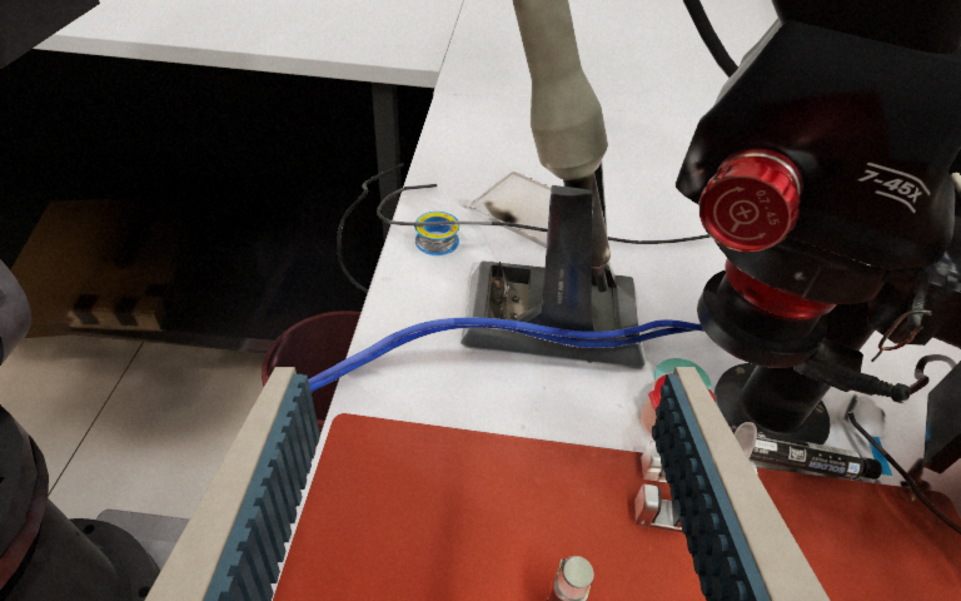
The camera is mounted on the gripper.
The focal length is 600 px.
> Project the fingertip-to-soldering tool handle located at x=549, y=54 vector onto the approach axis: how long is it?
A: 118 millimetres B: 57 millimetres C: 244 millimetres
C
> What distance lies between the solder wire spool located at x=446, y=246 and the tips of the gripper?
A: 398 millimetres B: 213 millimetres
A
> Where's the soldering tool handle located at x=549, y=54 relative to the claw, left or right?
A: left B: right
B
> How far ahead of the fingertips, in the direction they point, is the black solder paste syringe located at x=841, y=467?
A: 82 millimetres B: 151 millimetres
B
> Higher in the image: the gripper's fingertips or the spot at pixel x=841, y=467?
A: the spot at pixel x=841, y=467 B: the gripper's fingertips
B
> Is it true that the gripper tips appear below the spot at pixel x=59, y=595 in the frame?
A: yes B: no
B
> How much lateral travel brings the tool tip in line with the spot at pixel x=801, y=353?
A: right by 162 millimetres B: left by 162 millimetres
A
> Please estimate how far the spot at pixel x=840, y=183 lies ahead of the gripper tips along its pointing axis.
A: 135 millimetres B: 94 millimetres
B
